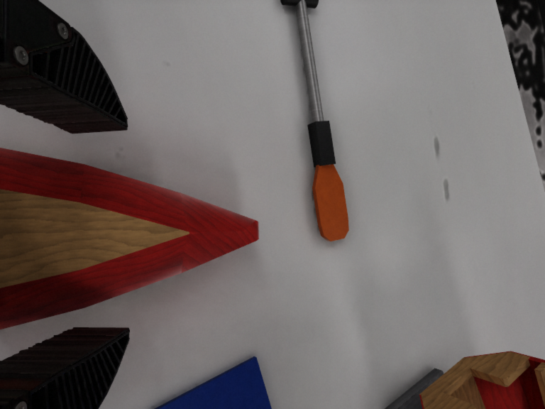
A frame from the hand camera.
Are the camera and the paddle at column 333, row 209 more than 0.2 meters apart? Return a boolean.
True

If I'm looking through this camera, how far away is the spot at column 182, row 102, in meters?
0.246 meters.

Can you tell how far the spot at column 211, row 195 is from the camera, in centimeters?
25.1 centimeters.

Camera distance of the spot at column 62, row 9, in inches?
8.6 inches.

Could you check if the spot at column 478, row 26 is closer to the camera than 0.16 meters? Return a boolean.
False

